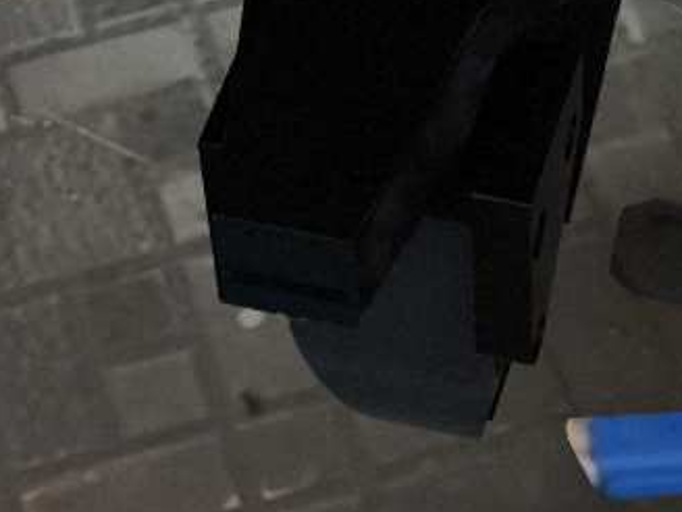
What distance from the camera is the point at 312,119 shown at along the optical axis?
0.978ft

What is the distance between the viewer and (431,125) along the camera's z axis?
0.982 ft

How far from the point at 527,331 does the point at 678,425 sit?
0.434 feet

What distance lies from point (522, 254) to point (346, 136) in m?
0.04

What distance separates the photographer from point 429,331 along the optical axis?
34.6 centimetres

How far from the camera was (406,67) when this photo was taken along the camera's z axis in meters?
0.30

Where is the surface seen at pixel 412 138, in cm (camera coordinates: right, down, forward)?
(0.7, -1.2, 29.6)

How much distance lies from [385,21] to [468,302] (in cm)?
4.8

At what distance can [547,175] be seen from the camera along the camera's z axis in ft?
1.06

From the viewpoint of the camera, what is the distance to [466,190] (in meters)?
0.32

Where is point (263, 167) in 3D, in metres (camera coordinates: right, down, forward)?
(-0.008, -0.009, 0.295)

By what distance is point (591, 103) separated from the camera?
1.351ft

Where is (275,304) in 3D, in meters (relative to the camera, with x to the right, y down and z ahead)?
(-0.007, 0.005, 0.302)

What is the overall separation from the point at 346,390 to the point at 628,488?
9.7 cm

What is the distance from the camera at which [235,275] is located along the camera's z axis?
0.30 meters

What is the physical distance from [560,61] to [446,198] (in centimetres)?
2.3

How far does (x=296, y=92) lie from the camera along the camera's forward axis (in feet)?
0.98
